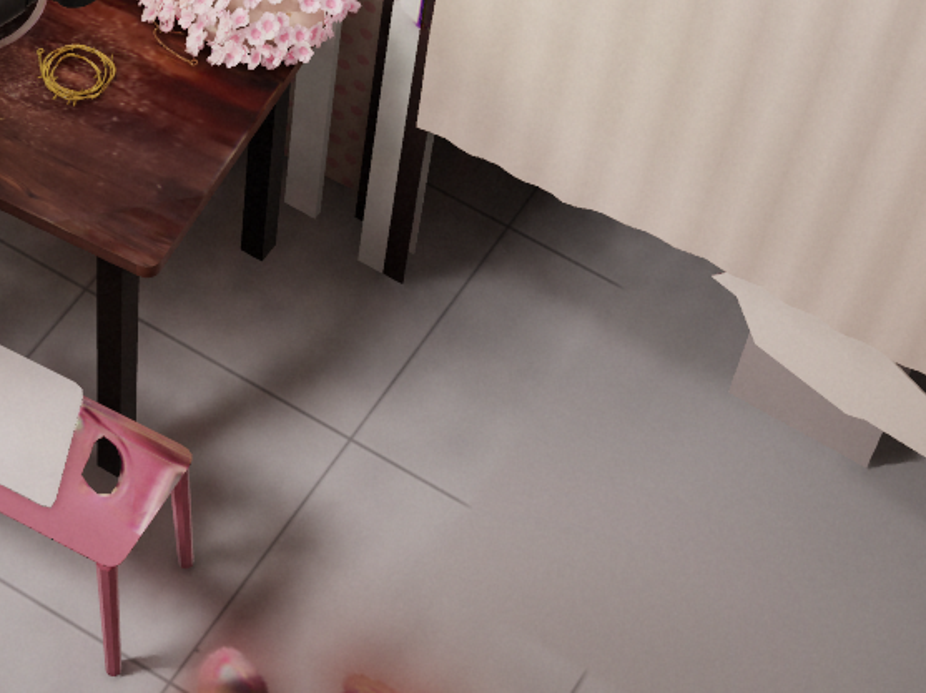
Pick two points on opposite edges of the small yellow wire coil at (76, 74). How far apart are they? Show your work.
Physical size ≈ 13.0 cm
Opposite edges: (38, 77), (116, 72)
Size in the image = √((116 - 38)² + (77 - 72)²) = 78 px
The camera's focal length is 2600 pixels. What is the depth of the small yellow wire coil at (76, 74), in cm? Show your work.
Depth = focal length × physical size / size in the image = 2600 × 13.0 / 78 = 433.3 cm
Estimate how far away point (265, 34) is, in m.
4.348
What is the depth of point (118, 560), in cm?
423.3
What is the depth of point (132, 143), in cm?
428.3
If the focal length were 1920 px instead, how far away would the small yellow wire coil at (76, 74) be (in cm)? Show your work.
Depth = focal length × physical size / size in the image = 1920 × 13.0 / 78 = 320.0 cm
